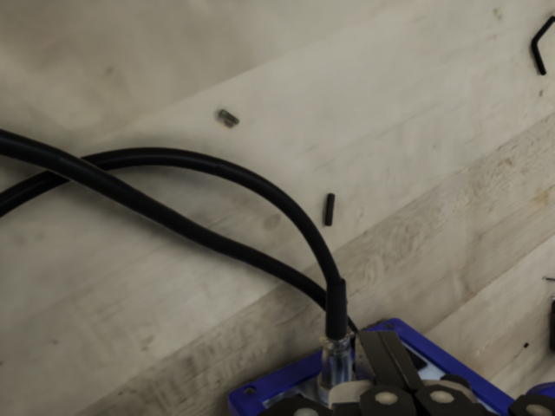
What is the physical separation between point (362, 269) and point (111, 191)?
0.14 m

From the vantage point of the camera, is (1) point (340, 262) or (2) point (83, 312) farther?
(1) point (340, 262)

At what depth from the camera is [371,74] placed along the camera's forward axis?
21.2 cm

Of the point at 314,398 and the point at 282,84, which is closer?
the point at 282,84

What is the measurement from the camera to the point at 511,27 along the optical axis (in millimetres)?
249

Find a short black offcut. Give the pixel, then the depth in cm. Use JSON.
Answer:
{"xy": [329, 219], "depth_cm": 22.3}

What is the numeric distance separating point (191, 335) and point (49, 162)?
0.10m

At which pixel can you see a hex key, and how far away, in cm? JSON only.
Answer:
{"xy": [550, 20], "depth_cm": 26.0}

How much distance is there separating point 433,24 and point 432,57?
0.045 feet

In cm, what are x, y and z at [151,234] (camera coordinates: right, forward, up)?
(-4.4, 18.3, -0.9)

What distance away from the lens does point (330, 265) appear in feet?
0.64

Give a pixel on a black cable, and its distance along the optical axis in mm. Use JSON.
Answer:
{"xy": [146, 204], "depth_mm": 161}

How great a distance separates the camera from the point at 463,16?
22.9 cm

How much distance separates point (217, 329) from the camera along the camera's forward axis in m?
0.21

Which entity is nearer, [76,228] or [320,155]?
[76,228]

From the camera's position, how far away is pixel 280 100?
192 mm

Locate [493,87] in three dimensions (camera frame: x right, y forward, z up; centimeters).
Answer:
(10.6, 25.8, 5.9)

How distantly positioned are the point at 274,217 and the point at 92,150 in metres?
0.08

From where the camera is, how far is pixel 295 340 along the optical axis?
0.24 metres

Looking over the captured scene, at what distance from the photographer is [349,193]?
0.23 meters
